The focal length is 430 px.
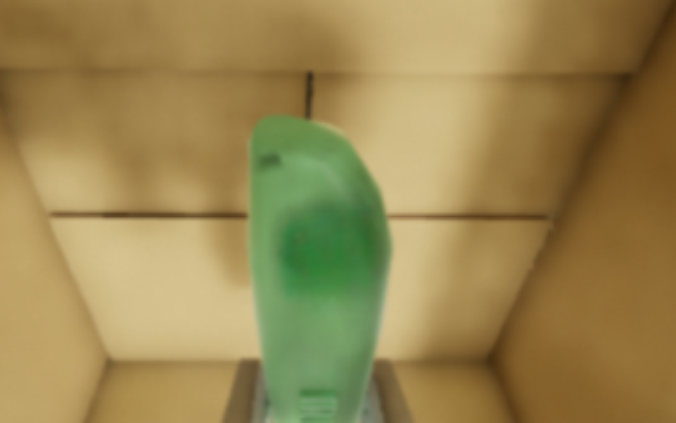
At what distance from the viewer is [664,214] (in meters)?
0.147

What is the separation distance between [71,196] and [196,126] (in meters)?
0.068

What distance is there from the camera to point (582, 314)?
190 millimetres

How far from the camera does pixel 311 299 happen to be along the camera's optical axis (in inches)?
2.62

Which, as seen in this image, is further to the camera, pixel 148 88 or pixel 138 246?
pixel 138 246

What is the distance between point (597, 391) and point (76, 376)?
0.771 ft

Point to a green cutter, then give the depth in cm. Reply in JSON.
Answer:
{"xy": [319, 349], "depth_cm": 7.6}

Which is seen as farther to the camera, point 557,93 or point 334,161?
point 557,93

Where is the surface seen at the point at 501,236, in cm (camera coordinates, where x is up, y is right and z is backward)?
(-0.9, 7.2, -20.5)

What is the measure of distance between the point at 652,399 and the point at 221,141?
17.1cm

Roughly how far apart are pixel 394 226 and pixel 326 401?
4.62 inches

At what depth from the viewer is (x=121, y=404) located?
235 millimetres

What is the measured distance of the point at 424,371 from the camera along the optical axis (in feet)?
0.878

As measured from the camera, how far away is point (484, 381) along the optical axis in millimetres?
267

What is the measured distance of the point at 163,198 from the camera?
17.8cm

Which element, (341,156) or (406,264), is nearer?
(341,156)

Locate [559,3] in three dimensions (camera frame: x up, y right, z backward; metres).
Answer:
(0.066, 0.068, -0.135)

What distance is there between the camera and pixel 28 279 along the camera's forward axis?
16.9 cm
